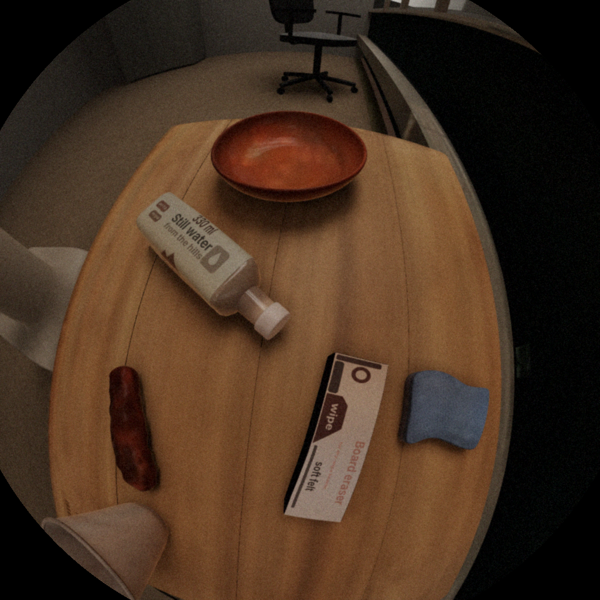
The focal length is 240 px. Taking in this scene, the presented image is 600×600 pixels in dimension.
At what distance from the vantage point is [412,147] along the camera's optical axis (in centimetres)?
36.1

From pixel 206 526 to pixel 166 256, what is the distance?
286 mm

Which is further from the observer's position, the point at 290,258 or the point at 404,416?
the point at 290,258

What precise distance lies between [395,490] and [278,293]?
0.810 feet

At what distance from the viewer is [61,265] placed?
0.413 m

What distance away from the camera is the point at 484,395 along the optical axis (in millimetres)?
191

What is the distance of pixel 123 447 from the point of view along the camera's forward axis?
15.1 cm

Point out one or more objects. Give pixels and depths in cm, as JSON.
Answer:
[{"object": "blue grey sponge", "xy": [441, 397], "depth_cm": 19.1}, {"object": "white bottle", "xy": [217, 275], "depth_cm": 19.3}, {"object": "reddish brown bumpy bar", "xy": [127, 382], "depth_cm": 17.9}]

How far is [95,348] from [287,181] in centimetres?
33.2

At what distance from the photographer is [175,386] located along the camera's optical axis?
0.678 feet

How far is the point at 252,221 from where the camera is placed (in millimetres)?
276

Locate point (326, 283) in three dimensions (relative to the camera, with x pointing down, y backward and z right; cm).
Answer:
(-1.7, -25.1, 2.8)

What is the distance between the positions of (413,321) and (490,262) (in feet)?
0.925

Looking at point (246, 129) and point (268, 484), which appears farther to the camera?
point (246, 129)

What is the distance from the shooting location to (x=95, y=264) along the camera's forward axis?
0.251 metres

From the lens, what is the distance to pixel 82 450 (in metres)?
0.164

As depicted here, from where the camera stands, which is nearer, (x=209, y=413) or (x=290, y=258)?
(x=209, y=413)

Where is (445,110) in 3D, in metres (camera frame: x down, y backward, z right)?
(-0.657, -0.524, 0.505)
